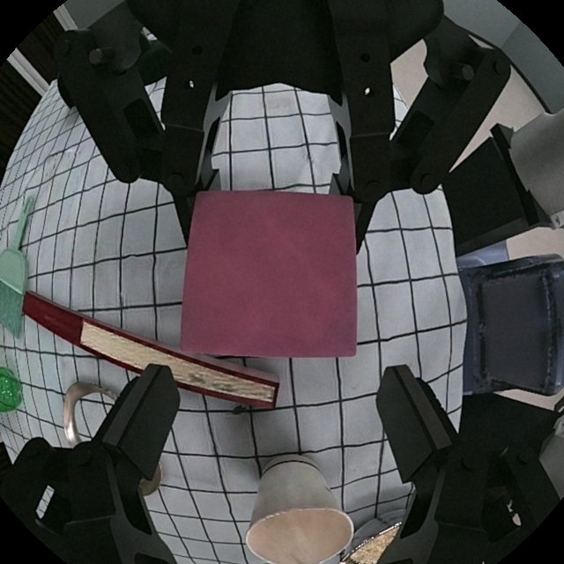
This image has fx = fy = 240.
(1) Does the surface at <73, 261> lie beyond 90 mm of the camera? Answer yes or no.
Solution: Yes.
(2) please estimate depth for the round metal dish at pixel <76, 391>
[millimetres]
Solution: 174 mm.
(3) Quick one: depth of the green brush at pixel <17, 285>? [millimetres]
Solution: 183 mm.
